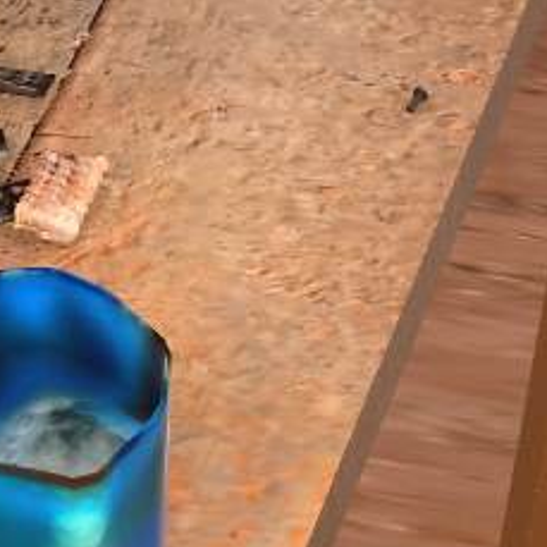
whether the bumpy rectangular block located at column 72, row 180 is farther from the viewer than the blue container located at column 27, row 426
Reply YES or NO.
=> YES.
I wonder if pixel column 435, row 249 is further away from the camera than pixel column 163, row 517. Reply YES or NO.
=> YES.
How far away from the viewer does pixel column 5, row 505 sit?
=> 10.1 feet.
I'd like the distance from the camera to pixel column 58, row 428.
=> 10.5 feet.
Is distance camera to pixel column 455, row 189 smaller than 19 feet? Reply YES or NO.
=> YES.
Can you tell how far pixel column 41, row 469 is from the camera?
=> 10.4 feet.
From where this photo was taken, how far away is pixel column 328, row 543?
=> 11.3 feet.
